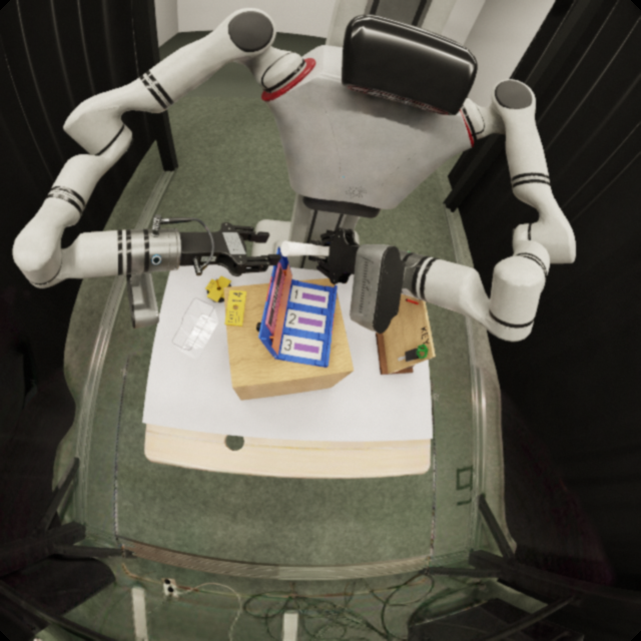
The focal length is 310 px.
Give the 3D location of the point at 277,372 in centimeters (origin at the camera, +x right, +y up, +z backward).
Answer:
(-8.1, -9.8, -57.7)

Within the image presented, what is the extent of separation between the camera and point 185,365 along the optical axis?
75.5cm

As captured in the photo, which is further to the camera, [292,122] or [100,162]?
[292,122]

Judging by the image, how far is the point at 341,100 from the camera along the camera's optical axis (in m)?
0.362

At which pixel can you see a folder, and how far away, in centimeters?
(302, 300), 63.7 centimeters

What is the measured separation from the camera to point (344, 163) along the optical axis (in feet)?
1.572

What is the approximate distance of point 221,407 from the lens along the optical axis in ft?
2.410

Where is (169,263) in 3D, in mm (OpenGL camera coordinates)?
(-191, 72, -354)

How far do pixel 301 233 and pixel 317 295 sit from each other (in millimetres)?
382

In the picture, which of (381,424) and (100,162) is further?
(381,424)

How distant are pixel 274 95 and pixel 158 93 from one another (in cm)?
17.2

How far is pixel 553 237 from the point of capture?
1.187ft

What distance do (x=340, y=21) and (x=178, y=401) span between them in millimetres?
905

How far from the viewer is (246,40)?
0.287 meters

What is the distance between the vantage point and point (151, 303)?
391 mm

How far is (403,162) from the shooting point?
468 mm

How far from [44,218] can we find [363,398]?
0.786 meters

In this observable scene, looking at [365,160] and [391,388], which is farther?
[391,388]

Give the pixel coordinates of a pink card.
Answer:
[270, 319]
